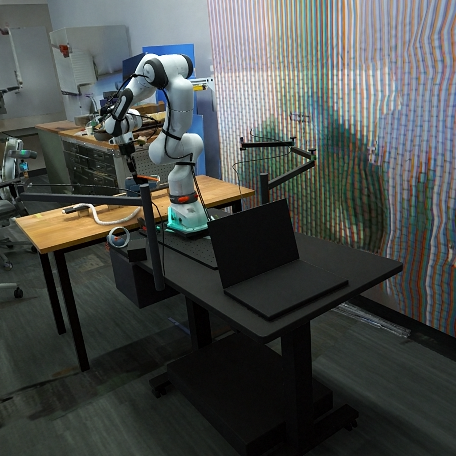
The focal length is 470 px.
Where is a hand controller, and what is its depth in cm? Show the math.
Position in the image: (113, 242)
Opposite edges: (111, 229), (126, 244)
Size in pixels = √((126 - 111)² + (244 - 229)²) = 21 px
True size ≈ 9.3 cm
Depth = focal length × true size / size in pixels = 470 × 9.3 / 21 = 208.1 cm
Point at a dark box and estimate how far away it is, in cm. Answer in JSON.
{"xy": [140, 254], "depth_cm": 187.4}
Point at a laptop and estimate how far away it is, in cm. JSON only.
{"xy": [290, 287], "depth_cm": 152.7}
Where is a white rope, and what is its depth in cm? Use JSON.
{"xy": [132, 216], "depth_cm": 240.9}
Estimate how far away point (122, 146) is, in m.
2.248
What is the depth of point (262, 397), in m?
1.898
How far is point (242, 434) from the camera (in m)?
1.724
